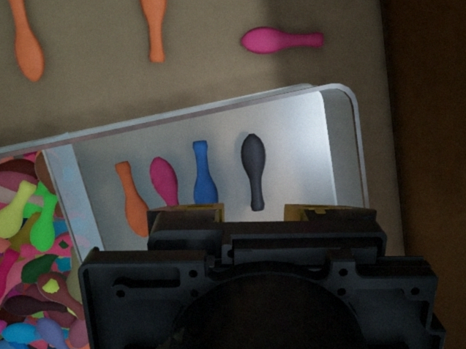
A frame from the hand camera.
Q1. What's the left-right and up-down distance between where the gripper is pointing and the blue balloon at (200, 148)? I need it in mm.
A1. Left 30 millimetres / up 25 millimetres

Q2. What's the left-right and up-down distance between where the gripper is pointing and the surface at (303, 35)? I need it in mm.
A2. Right 30 millimetres / up 86 millimetres

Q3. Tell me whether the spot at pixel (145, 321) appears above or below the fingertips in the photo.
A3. Below

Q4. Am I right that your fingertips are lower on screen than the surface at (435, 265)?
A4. No

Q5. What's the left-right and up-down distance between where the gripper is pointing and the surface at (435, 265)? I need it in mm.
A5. Right 115 millimetres / down 48 millimetres

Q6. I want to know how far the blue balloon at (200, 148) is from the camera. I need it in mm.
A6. 250 millimetres

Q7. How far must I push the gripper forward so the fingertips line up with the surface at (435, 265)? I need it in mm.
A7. 35 millimetres

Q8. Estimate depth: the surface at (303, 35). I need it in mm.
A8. 248 millimetres

